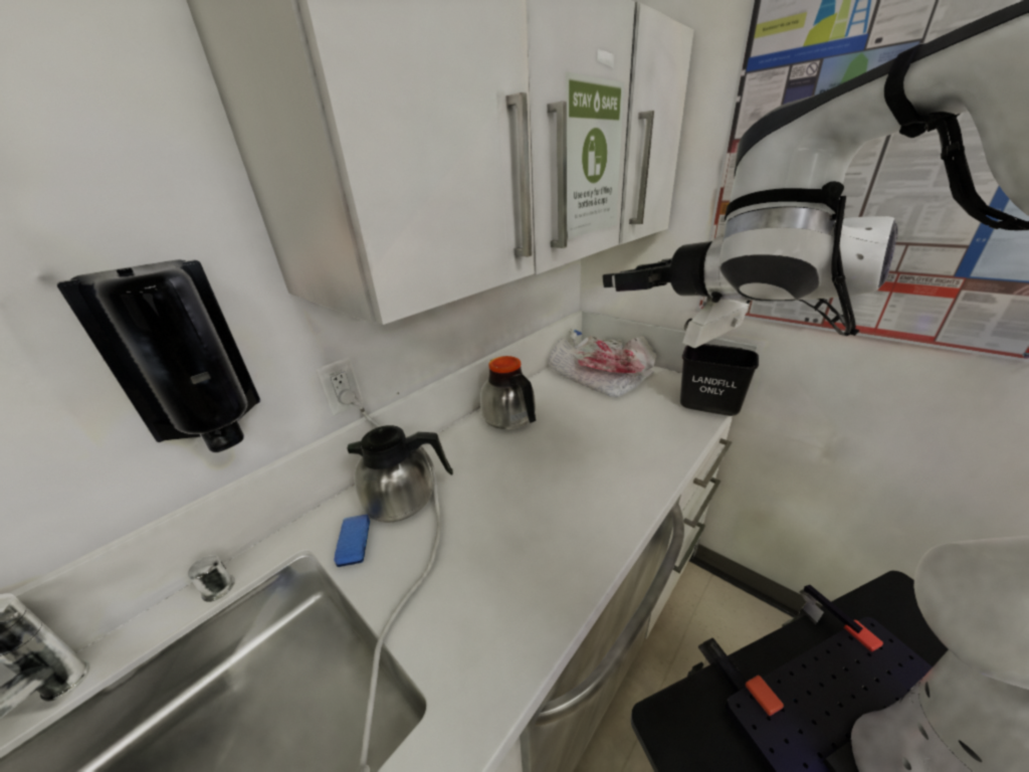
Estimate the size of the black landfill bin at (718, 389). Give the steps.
Real size ≈ 20.0 cm
Edges: (714, 412), (722, 346)
Size in the image = √((722 - 714)² + (412 - 346)²) = 66 px
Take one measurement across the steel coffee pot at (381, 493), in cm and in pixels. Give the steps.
Real size ≈ 20.4 cm
Edges: (354, 486), (450, 466)
Size in the image = √((450 - 354)² + (486 - 466)²) = 98 px
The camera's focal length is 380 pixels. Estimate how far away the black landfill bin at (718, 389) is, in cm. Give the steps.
Distance from the camera = focal length · real size / size in the image = 380 · 20.0 / 66 = 115.2 cm
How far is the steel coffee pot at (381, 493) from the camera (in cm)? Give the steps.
Distance from the camera = focal length · real size / size in the image = 380 · 20.4 / 98 = 79.1 cm
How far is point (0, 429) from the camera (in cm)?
51.7
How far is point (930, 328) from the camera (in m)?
0.90
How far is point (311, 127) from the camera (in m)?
0.45
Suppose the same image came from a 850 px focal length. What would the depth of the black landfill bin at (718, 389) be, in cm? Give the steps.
Distance from the camera = focal length · real size / size in the image = 850 · 20.0 / 66 = 257.6 cm
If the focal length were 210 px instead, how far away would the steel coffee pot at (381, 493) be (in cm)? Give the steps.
Distance from the camera = focal length · real size / size in the image = 210 · 20.4 / 98 = 43.7 cm
